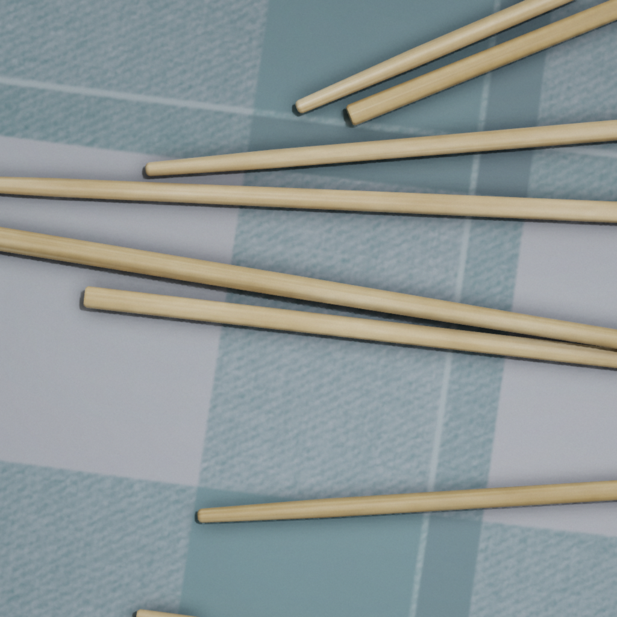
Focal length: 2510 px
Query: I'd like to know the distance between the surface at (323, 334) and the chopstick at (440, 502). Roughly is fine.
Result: 2 inches
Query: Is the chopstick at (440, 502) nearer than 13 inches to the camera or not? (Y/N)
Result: N
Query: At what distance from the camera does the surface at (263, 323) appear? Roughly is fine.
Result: 24 inches
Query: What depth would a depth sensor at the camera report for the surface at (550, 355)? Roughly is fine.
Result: 24 inches
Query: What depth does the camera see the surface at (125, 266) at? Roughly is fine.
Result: 24 inches
